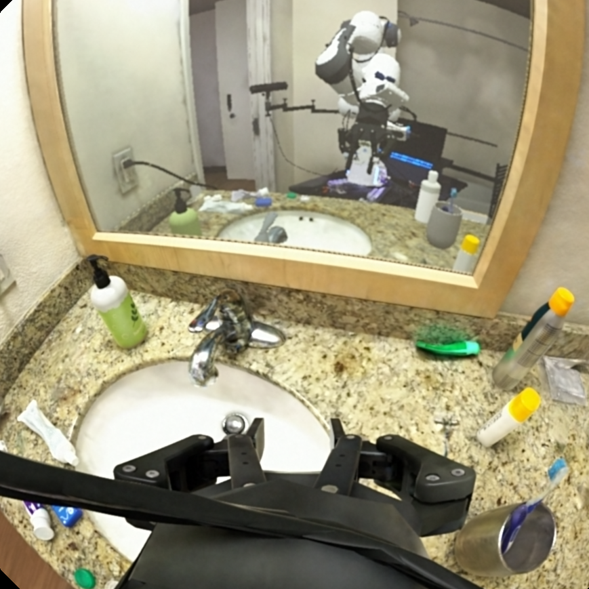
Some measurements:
What depth does the camera see the white bottle seen at (499, 429) at?
A) 269 millimetres
B) 549 millimetres
Answer: A
Between pixel (380, 513) and the white tube seen at (29, 414), which is further from where the shot was taken?
A) the white tube seen at (29, 414)
B) pixel (380, 513)
Answer: A
Estimate, in the real 3D scene, the distance from pixel (262, 278) to the white bottle seen at (499, 429).
A) 1047 millimetres
B) 655 millimetres
C) 256 millimetres
D) 409 millimetres
Answer: D
please estimate depth for the metal tap seen at (230, 338)
A) 116 millimetres
B) 417 millimetres
C) 220 millimetres
D) 790 millimetres
Answer: B
what depth is the silver flat packet seen at (571, 392) at
A) 322 millimetres
B) 1517 millimetres
C) 699 millimetres
Answer: A
How far into the scene is pixel (228, 466), counting from the camera?
A) 64 millimetres
B) 34 millimetres
C) 121 millimetres
Answer: C
